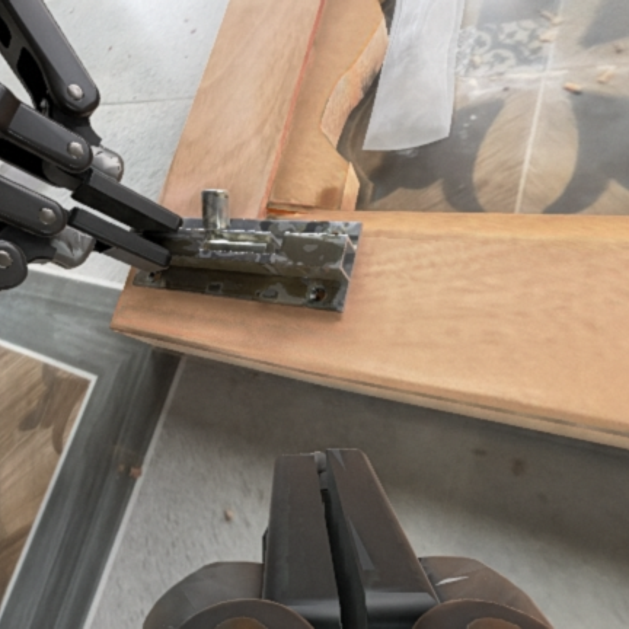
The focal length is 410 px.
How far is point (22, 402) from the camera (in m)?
0.231
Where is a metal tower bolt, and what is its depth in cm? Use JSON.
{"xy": [256, 249], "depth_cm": 14.7}
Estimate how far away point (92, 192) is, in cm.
14.8
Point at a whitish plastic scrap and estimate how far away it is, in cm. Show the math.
Pixel: (409, 117)
Edges: (381, 70), (454, 80)
Span in the image = sqrt((454 - 381)**2 + (80 - 70)**2) = 74 px
True span ~ 3.3 cm
Depth = focal length * true span / span in the image = 410 * 3.3 / 74 = 18.3 cm
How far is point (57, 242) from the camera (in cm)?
13.7
